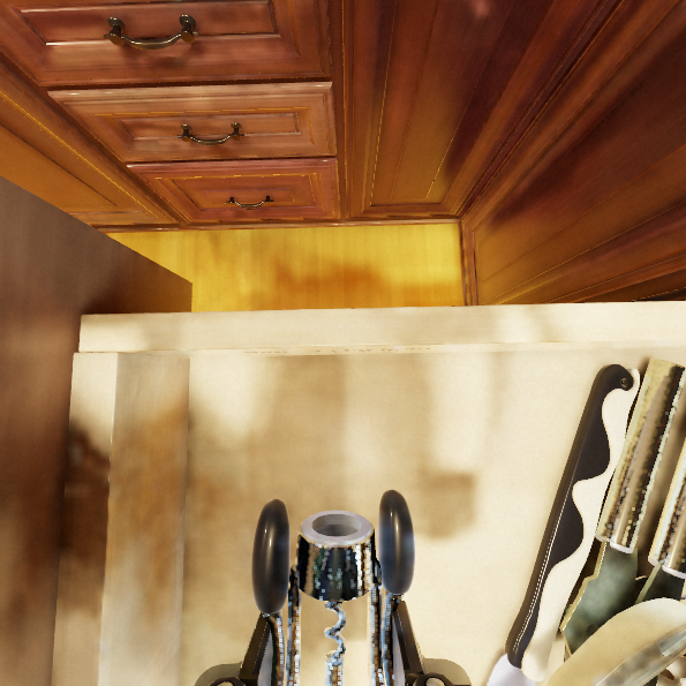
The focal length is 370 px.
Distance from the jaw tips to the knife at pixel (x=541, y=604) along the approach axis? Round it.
5 cm
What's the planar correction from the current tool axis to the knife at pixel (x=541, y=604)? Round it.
right 10 cm / down 2 cm
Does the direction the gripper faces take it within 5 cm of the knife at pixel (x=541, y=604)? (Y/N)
N
